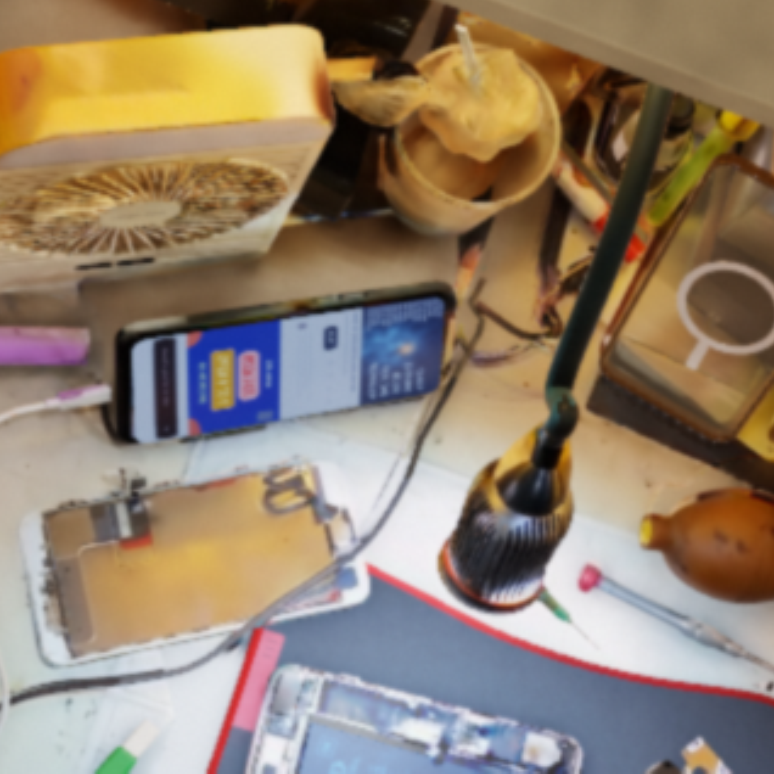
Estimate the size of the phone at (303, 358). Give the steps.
True span ≈ 16.6 cm
Edge pixels: (114, 386), (455, 337)
Span in pixels = √((455 - 114)² + (386 - 337)²) = 345 px
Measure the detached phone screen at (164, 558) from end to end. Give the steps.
True span ≈ 15.6 cm
Edge pixels: (31, 587), (355, 519)
Span in pixels = √((355 - 31)² + (587 - 519)²) = 331 px
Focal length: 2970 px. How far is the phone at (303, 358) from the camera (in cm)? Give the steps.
Distance = focal length × true span / span in pixels = 2970 × 16.6 / 345 = 142.9 cm
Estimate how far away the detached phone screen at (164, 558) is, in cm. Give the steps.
Distance = focal length × true span / span in pixels = 2970 × 15.6 / 331 = 140.0 cm
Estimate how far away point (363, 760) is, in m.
1.41
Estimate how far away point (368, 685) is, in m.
1.42
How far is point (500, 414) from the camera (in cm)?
148.5
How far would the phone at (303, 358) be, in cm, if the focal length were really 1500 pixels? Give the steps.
Distance = focal length × true span / span in pixels = 1500 × 16.6 / 345 = 72.2 cm
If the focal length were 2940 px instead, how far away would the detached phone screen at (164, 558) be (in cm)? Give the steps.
Distance = focal length × true span / span in pixels = 2940 × 15.6 / 331 = 138.6 cm
